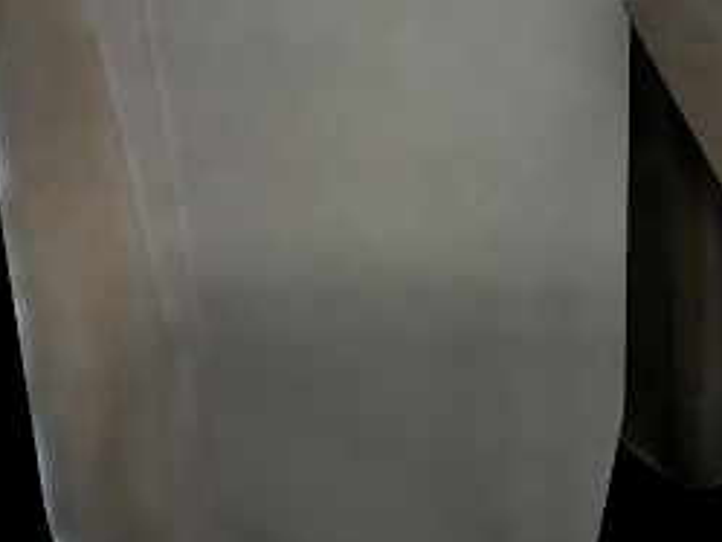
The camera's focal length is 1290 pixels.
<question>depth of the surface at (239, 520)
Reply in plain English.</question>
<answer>The distance from the camera to the surface at (239, 520) is 12.0 centimetres.</answer>
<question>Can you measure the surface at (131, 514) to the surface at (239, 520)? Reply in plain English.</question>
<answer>Between the surface at (131, 514) and the surface at (239, 520), the distance is 1.0 centimetres.</answer>
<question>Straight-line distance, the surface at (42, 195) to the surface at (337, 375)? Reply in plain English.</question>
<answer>A string stretched from the surface at (42, 195) to the surface at (337, 375) would measure 3.2 centimetres.</answer>
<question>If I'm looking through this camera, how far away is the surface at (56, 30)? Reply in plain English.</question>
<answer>Relative to the camera, the surface at (56, 30) sits at a depth of 11.6 centimetres.</answer>
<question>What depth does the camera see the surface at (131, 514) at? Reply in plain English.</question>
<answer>Seen from the camera, the surface at (131, 514) lies at a depth of 12.0 centimetres.</answer>
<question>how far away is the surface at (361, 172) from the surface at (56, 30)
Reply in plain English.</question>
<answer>The surface at (56, 30) and the surface at (361, 172) are 3.1 centimetres apart.</answer>
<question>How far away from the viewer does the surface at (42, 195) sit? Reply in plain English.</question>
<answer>The depth of the surface at (42, 195) is 11.9 centimetres.</answer>
